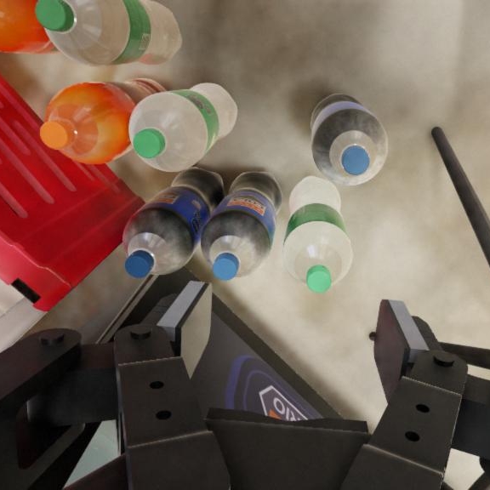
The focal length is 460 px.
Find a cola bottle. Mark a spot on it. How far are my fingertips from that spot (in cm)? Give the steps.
Where the fingertips would meet: pixel (294, 319), depth ≈ 15.5 cm
Cola bottle: pixel (339, 122), depth ≈ 52.5 cm
Ahead = object depth - fingertip depth = 52.5 - 15.5 = 37.0 cm
Right of the fingertips ≈ 4.1 cm
Down from the fingertips ≈ -16.7 cm
Distance = sqrt(ahead^2 + right^2 + down^2) = sqrt(37.0^2 + 4.1^2 + (-16.7)^2) = 40.8 cm
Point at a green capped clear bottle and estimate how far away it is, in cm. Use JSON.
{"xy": [311, 242], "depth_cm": 56.6}
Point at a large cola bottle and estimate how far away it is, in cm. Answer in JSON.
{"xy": [171, 239], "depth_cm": 57.2}
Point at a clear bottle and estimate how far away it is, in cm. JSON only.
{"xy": [207, 104], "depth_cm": 59.8}
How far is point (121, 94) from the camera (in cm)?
56.9
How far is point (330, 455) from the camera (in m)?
0.079
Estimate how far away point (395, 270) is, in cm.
91.2
